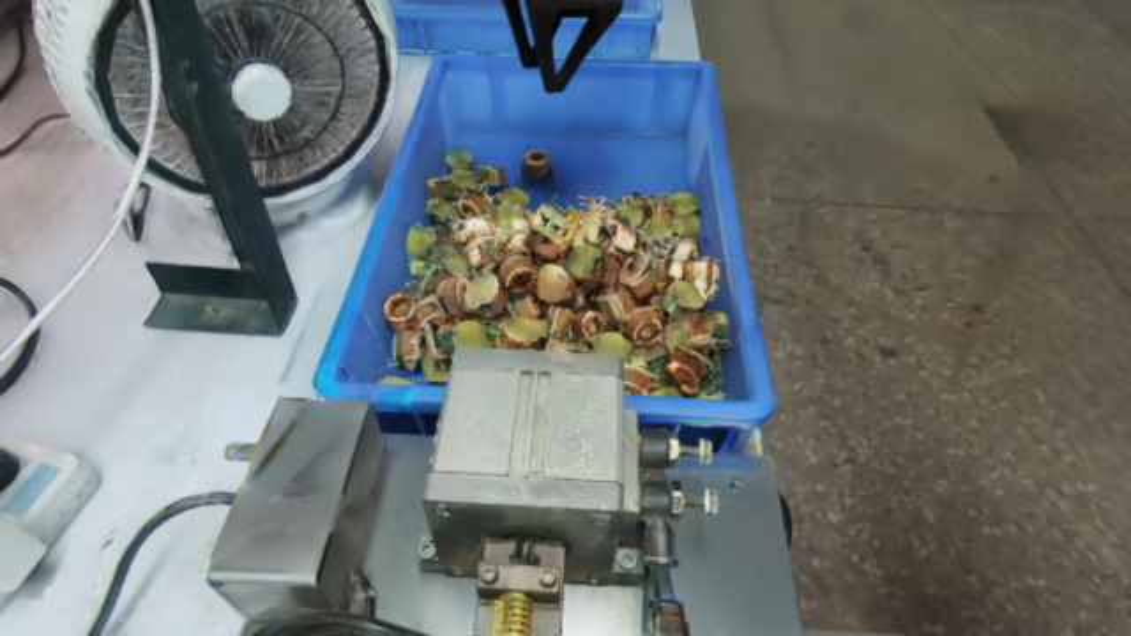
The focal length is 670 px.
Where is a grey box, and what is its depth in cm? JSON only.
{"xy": [273, 573], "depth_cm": 31.4}
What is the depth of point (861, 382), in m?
1.43
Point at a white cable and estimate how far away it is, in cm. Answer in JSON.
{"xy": [149, 122], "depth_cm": 36.1}
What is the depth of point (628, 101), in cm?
71.6
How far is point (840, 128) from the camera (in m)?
2.09
